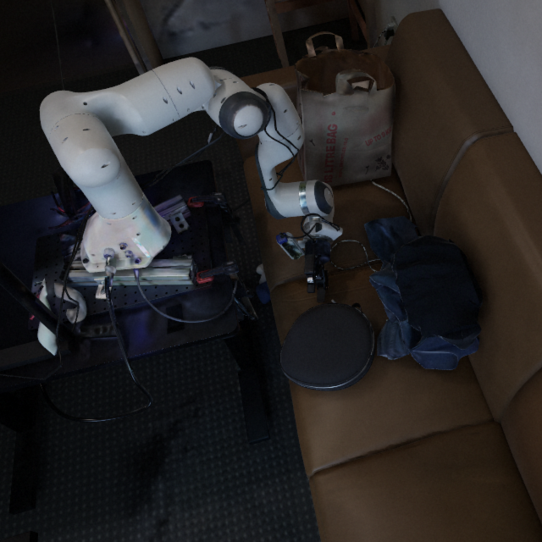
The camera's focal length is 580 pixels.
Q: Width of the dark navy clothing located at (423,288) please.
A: Maybe 0.18 metres.
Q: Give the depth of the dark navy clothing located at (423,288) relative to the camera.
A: The camera is 1.38 metres from the dark navy clothing located at (423,288).
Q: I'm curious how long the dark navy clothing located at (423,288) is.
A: I'd put the dark navy clothing located at (423,288) at 0.30 metres.
